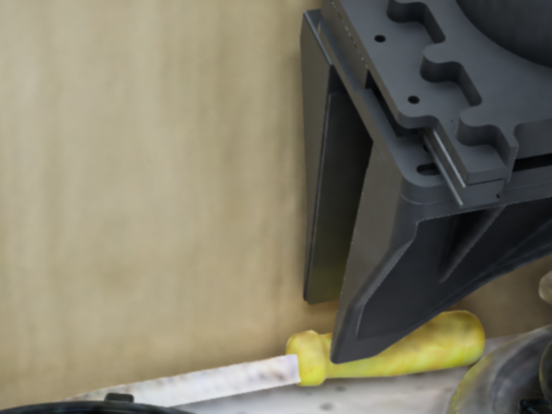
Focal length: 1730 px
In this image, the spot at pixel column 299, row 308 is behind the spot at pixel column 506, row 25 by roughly 91 mm.
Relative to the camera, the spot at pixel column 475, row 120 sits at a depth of 347 mm.
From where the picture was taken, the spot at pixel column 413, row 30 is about 374 mm away.
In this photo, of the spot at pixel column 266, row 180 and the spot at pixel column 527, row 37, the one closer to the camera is the spot at pixel column 527, row 37.
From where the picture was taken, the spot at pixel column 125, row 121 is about 412 mm away.
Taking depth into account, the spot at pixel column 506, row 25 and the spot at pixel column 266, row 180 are 95 mm apart.
